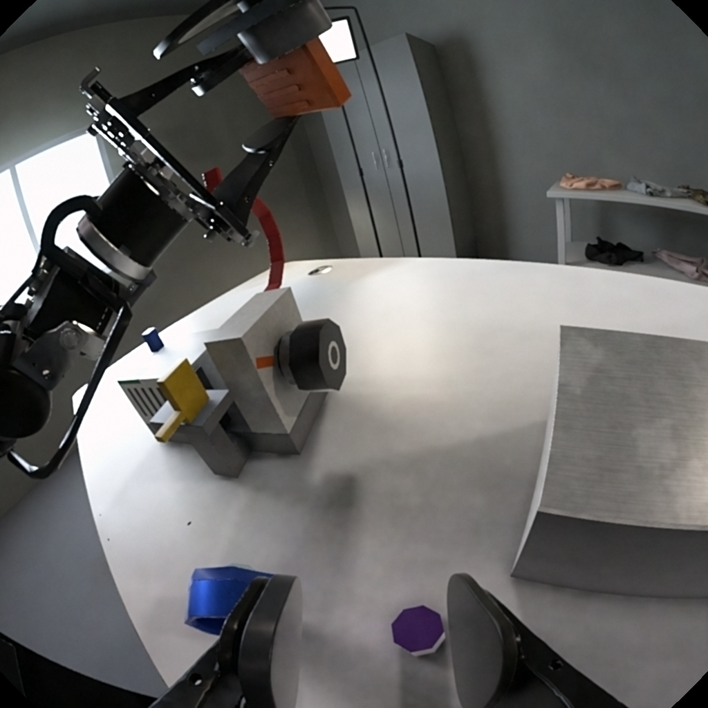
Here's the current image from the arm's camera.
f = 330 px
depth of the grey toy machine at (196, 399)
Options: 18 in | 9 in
9 in

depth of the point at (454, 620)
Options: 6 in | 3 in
3 in

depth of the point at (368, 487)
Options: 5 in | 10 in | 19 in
10 in

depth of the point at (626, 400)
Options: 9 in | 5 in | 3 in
5 in

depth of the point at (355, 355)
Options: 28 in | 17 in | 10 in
17 in

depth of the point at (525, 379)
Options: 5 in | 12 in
12 in

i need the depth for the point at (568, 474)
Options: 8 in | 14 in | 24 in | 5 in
5 in

